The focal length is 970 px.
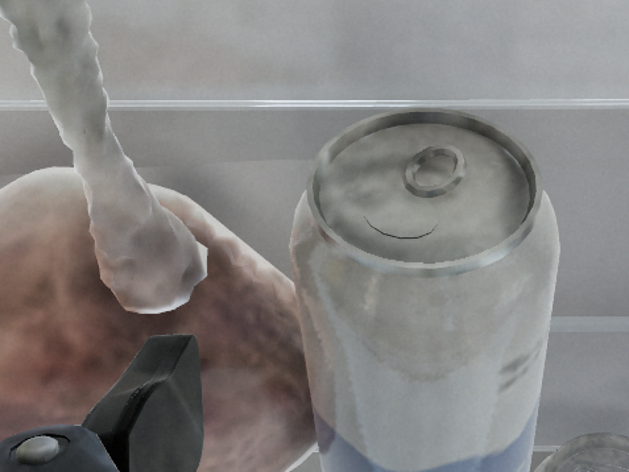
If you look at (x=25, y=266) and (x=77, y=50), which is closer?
(x=77, y=50)

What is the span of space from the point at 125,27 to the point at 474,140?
10.5cm

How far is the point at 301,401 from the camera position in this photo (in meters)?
0.291

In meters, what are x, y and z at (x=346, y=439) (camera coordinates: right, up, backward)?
(0.009, -0.053, -0.255)

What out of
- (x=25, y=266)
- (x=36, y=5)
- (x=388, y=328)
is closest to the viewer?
(x=36, y=5)

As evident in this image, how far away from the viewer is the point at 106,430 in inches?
4.78

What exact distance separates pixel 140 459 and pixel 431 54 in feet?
0.577

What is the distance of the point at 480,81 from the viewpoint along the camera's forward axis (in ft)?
0.911

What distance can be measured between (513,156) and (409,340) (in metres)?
0.053

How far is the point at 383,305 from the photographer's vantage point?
210 millimetres

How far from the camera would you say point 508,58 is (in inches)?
10.64

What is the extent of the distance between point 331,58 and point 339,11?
0.017m

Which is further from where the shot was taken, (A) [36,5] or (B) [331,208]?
(B) [331,208]

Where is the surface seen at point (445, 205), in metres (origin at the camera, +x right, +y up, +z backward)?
(0.030, 0.007, -0.218)

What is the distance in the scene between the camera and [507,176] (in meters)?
0.223

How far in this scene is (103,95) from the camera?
0.213 meters

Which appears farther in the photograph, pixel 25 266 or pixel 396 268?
pixel 25 266

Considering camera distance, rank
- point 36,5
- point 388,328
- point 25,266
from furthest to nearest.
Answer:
point 25,266, point 388,328, point 36,5

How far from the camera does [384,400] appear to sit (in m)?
0.231

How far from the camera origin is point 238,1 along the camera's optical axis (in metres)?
0.264

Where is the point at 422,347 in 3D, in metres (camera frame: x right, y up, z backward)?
(0.024, -0.025, -0.213)

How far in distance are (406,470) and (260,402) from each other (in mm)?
54

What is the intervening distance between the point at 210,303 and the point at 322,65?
0.249 feet
